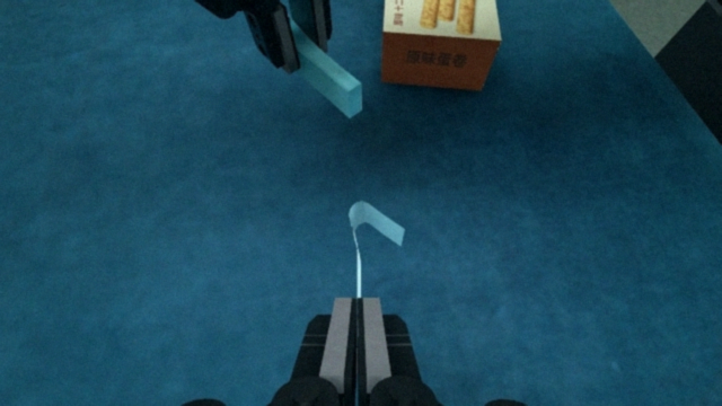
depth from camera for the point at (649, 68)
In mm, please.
Maybe 296 millimetres.
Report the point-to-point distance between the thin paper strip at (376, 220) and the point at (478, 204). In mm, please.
About 139 millimetres, straight-line.
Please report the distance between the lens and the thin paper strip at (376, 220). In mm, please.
Its depth is about 125 millimetres.
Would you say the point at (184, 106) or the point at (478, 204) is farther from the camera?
Probably the point at (184, 106).
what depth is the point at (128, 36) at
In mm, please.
About 330 millimetres.
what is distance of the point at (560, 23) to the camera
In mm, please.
Roughly 325 millimetres.
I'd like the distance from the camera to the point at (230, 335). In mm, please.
204 millimetres or so.
